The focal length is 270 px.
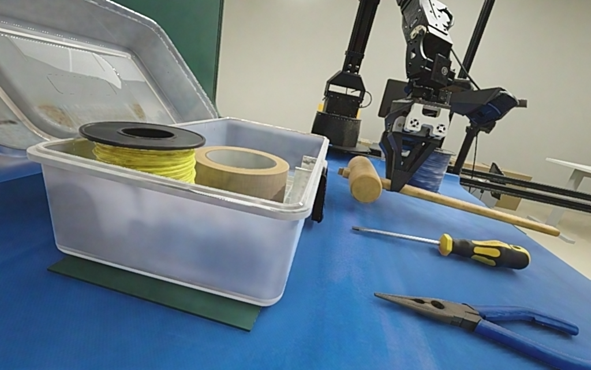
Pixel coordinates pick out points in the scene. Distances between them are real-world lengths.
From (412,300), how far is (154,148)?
0.681 feet

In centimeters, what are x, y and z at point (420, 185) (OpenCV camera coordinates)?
(23.9, 0.1, 50.9)

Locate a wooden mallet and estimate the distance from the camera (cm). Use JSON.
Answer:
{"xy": [490, 215], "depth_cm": 36.5}

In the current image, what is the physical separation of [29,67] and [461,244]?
0.472m

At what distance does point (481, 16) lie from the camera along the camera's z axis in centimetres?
69.4

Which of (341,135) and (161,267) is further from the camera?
(341,135)

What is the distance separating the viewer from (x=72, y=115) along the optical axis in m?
0.272

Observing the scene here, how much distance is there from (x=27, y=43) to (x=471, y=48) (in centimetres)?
90.0

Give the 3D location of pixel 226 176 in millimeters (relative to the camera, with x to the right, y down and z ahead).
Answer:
(-66, -8, 255)

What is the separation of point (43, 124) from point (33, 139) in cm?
1.6

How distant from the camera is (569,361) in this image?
0.170 meters

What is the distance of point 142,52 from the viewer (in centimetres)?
43.9

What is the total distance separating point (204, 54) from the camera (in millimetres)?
751

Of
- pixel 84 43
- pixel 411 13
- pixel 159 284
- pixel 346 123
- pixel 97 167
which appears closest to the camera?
pixel 97 167

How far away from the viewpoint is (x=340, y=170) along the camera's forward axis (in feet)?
1.270

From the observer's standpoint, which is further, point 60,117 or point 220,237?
point 60,117

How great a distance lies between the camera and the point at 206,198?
0.461ft

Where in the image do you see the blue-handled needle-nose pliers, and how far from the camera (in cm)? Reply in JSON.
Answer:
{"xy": [470, 313], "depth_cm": 19.6}

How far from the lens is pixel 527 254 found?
10.85 inches
